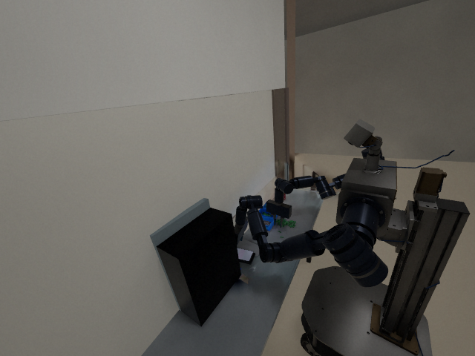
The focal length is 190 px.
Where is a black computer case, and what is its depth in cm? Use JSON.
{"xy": [200, 280], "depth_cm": 75.5}
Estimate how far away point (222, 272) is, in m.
0.868
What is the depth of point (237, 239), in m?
0.964
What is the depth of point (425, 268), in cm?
76.0
